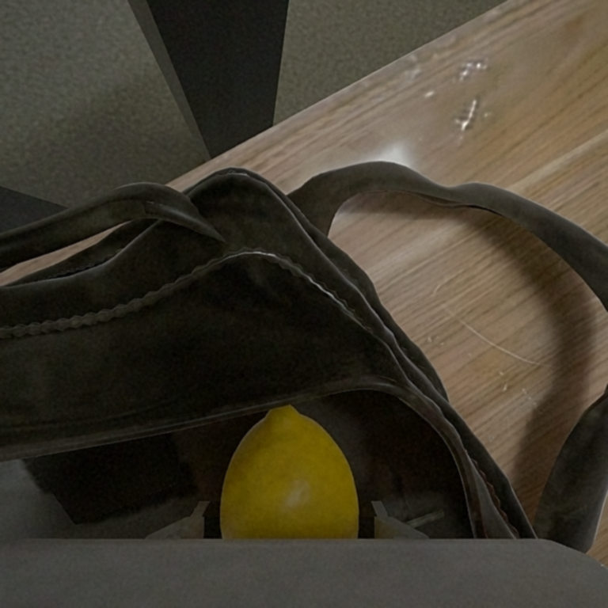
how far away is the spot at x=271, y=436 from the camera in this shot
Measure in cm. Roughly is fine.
14 centimeters.

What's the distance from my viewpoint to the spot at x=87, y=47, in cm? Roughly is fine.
95 centimeters.

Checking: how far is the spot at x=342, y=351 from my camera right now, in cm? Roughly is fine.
12 centimeters.

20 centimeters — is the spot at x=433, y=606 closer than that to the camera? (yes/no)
Yes.

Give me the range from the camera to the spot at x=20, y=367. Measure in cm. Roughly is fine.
12 centimeters.

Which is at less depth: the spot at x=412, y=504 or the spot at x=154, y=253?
The spot at x=154, y=253.

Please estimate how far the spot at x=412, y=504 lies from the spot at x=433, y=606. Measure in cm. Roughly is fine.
13 centimeters.

